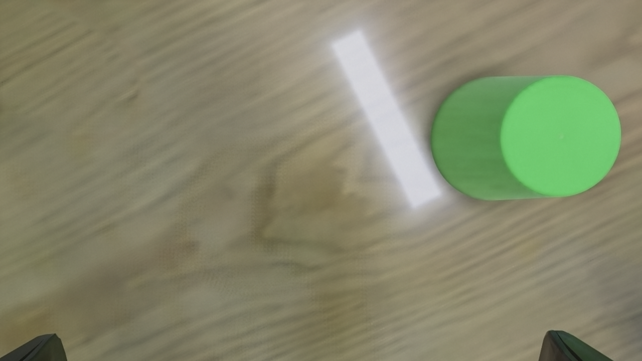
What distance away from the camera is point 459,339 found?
29.6 centimetres

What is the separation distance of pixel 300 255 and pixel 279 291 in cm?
2.1

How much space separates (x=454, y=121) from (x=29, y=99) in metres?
0.21

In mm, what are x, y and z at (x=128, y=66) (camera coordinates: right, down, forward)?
(-95, -56, 288)

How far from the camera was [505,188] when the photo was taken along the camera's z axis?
0.749 feet

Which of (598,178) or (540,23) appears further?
(540,23)

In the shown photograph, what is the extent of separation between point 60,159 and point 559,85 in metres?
0.23

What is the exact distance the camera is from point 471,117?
23.7cm

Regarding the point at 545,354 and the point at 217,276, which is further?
the point at 217,276

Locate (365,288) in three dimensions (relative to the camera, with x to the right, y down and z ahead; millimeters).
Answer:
(22, 55, 295)

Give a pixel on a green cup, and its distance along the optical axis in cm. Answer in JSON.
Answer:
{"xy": [484, 148], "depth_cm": 22.1}

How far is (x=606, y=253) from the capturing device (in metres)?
0.29

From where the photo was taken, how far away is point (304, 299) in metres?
0.29

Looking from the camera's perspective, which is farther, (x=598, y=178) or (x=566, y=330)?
(x=566, y=330)

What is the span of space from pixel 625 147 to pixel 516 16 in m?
0.09

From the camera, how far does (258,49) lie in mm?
288

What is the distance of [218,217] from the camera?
293 mm

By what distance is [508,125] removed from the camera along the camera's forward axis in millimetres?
205
